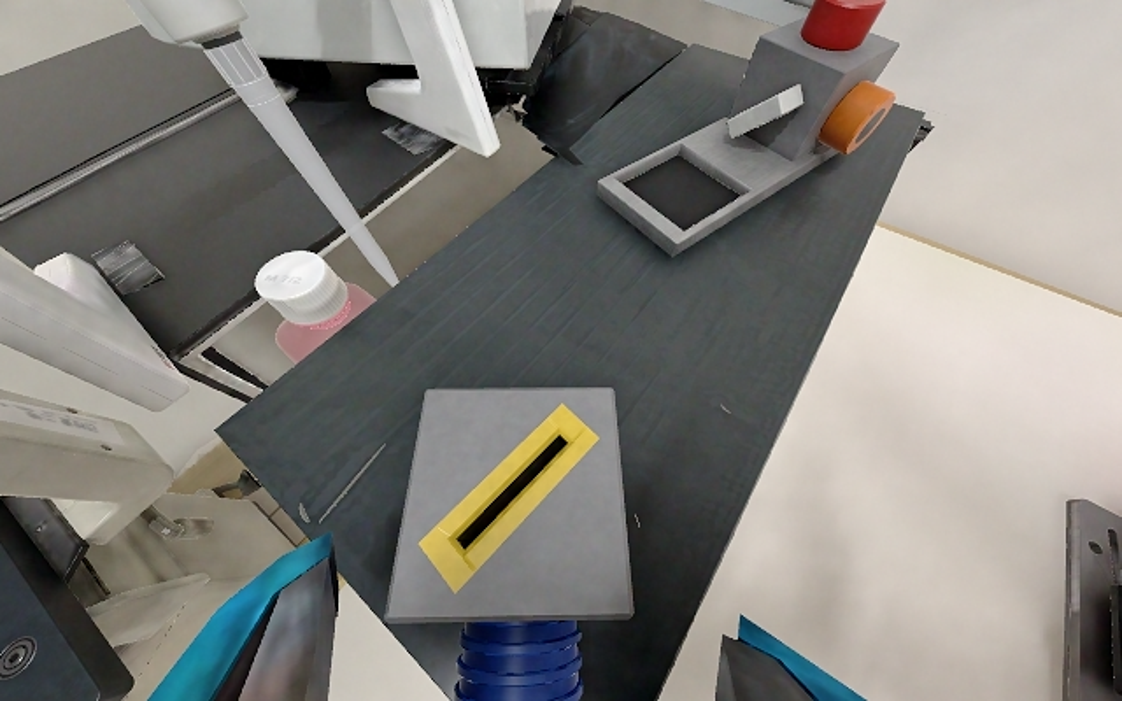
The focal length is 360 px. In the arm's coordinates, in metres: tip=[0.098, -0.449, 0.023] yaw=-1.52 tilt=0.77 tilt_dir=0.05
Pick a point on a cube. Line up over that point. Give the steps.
Cube: at (535, 512)
Going straight down, the gripper lands at: (536, 635)
Error right in the picture: about 0.000 m
Error up in the picture: about 0.034 m
Picture right, in the arm's axes = (cos(yaw), sin(yaw)) = (cos(-1.52), sin(-1.52)) = (0.051, -0.999)
Picture up, in the arm's axes = (-sin(yaw), cos(yaw)) = (0.999, 0.051)
Move = error right * picture right + error up * picture up = 0.000 * (0.051, -0.999) + 0.034 * (0.999, 0.051) = (0.034, 0.002) m
Goal = tip + move = (0.098, -0.449) + (0.034, 0.002) = (0.132, -0.447) m
Length of the move = sqrt(0.034^2 + 0.002^2) = 0.034 m
Lined up before moving (within 0.02 m)? 0.034 >= 0.02, so no
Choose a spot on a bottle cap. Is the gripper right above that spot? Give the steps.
Bottle cap: at (300, 290)
Going straight down, the gripper lands at: (536, 635)
Error right in the picture: about -0.144 m
Error up in the picture: about 0.156 m
Picture right, in the arm's axes = (cos(yaw), sin(yaw)) = (cos(-1.52), sin(-1.52)) = (0.051, -0.999)
Picture up, in the arm's axes = (-sin(yaw), cos(yaw)) = (0.999, 0.051)
Move = error right * picture right + error up * picture up = -0.144 * (0.051, -0.999) + 0.156 * (0.999, 0.051) = (0.149, 0.152) m
Goal = tip + move = (0.098, -0.449) + (0.149, 0.152) = (0.247, -0.297) m
Length of the move = sqrt(0.149^2 + 0.152^2) = 0.213 m
Lined up (within 0.02 m)? 0.213 >= 0.02, so no
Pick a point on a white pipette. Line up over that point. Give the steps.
White pipette: at (244, 74)
Going straight down, the gripper lands at: (536, 635)
Error right in the picture: about -0.135 m
Error up in the picture: about 0.210 m
Picture right, in the arm's axes = (cos(yaw), sin(yaw)) = (cos(-1.52), sin(-1.52)) = (0.051, -0.999)
Picture up, in the arm's axes = (-sin(yaw), cos(yaw)) = (0.999, 0.051)
Move = error right * picture right + error up * picture up = -0.135 * (0.051, -0.999) + 0.210 * (0.999, 0.051) = (0.203, 0.146) m
Goal = tip + move = (0.098, -0.449) + (0.203, 0.146) = (0.301, -0.303) m
Length of the move = sqrt(0.203^2 + 0.146^2) = 0.250 m
Lined up before moving (within 0.02 m)? 0.250 >= 0.02, so no
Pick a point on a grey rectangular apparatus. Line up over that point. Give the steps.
Grey rectangular apparatus: at (798, 111)
Going straight down, the gripper lands at: (536, 635)
Error right in the picture: about 0.184 m
Error up in the picture: about 0.308 m
Picture right, in the arm's axes = (cos(yaw), sin(yaw)) = (cos(-1.52), sin(-1.52)) = (0.051, -0.999)
Picture up, in the arm's axes = (-sin(yaw), cos(yaw)) = (0.999, 0.051)
Move = error right * picture right + error up * picture up = 0.184 * (0.051, -0.999) + 0.308 * (0.999, 0.051) = (0.317, -0.168) m
Goal = tip + move = (0.098, -0.449) + (0.317, -0.168) = (0.415, -0.617) m
Length of the move = sqrt(0.317^2 + (-0.168)^2) = 0.359 m
Lined up before moving (within 0.02 m)? 0.359 >= 0.02, so no
